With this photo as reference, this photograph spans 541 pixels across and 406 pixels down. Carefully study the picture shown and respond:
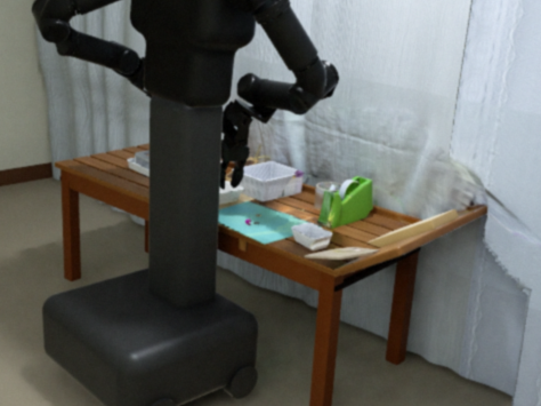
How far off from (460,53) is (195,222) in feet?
2.787

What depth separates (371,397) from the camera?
7.437 ft

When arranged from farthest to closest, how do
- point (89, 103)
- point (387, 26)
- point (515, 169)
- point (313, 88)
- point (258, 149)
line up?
point (89, 103) → point (258, 149) → point (387, 26) → point (515, 169) → point (313, 88)

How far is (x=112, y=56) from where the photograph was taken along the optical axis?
228.0cm

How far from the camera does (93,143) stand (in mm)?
3613

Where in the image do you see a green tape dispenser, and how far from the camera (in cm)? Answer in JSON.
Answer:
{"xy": [342, 209], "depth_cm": 231.1}

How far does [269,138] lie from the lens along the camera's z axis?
265.5 cm

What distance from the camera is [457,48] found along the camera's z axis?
6.946 ft

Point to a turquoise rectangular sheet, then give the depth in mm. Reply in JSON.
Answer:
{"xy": [264, 231], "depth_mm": 2227}

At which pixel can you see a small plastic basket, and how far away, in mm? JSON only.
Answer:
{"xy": [309, 240], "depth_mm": 2108}

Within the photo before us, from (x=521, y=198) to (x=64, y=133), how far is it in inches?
97.43

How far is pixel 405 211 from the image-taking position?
2386mm

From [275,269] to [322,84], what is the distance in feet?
1.774

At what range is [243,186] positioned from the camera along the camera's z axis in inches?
99.41

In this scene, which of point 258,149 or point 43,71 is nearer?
point 258,149

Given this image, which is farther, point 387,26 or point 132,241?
point 132,241

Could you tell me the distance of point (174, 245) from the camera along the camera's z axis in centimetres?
212.8

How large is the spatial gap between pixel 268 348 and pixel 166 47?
103.6 cm

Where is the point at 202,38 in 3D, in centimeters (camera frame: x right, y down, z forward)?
(-16.3, -39.5, 187.4)

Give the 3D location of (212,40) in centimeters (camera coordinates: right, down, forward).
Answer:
(-14.0, -39.3, 189.0)
